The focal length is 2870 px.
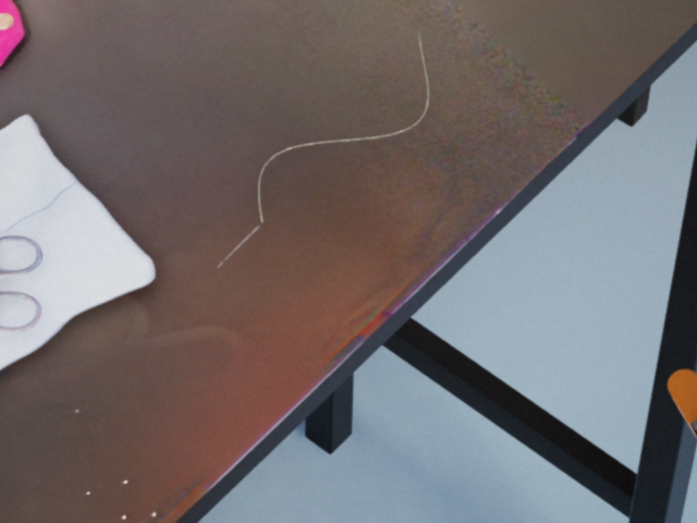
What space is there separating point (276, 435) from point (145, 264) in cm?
11.2

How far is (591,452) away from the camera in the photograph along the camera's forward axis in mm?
2154

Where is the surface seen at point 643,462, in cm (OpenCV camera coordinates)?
(21.3, 14.5, 207.8)

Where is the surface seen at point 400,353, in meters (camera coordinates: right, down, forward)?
(0.040, 0.072, 2.234)

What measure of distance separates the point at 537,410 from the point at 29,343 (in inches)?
33.46

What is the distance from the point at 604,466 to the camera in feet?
7.044

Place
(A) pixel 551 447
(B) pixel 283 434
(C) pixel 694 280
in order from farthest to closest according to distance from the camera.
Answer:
(A) pixel 551 447 → (C) pixel 694 280 → (B) pixel 283 434

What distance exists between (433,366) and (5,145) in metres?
0.806

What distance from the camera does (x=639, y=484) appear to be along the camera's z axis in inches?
82.70

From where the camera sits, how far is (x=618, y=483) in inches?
84.20

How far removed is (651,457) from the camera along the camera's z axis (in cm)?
206.5

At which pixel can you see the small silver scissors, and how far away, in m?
[1,293], 1.397 m

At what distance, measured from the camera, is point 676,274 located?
1894 millimetres

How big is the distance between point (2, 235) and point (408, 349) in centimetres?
83.1

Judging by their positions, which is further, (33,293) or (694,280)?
(694,280)

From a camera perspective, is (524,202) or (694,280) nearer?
(524,202)

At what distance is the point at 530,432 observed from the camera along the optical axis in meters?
2.172

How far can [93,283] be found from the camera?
4.607 ft
